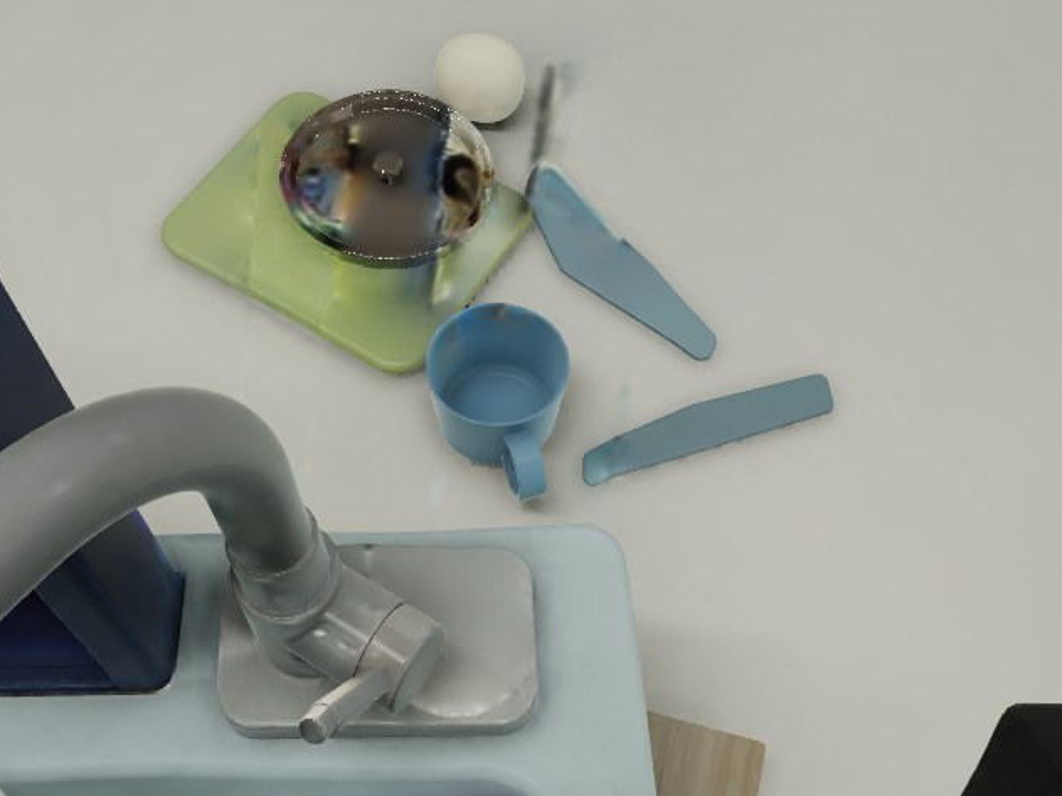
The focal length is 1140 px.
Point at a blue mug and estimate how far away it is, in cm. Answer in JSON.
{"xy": [488, 384], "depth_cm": 47.9}
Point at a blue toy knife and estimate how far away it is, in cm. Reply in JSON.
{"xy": [610, 463], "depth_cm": 45.8}
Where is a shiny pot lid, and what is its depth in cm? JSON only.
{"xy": [374, 184], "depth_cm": 51.6}
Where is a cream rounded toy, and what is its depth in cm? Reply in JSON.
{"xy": [492, 69], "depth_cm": 51.2}
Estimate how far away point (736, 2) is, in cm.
57.5
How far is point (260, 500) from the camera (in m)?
0.227
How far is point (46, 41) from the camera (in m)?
0.588
